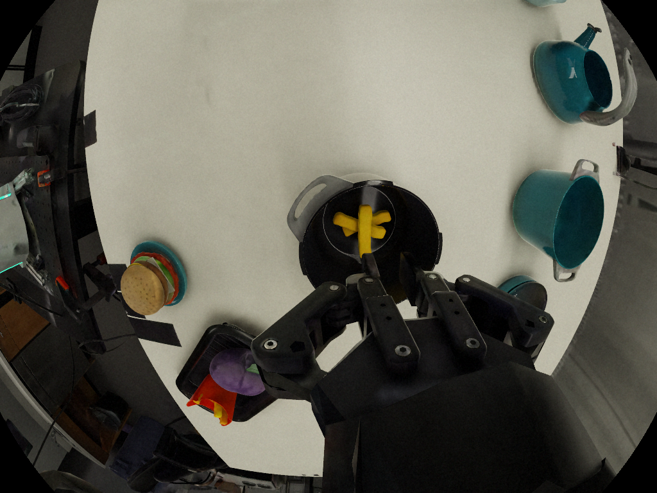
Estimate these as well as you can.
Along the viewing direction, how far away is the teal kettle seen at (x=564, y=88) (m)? 0.163m
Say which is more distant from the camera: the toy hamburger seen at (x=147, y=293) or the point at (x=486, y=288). the toy hamburger seen at (x=147, y=293)
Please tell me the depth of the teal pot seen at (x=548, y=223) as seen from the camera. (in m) 0.195m
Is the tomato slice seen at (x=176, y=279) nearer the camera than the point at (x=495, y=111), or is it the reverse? the point at (x=495, y=111)
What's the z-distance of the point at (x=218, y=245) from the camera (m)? 0.286m
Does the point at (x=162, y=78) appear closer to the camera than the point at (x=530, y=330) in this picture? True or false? false
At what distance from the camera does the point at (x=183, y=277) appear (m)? 0.289m
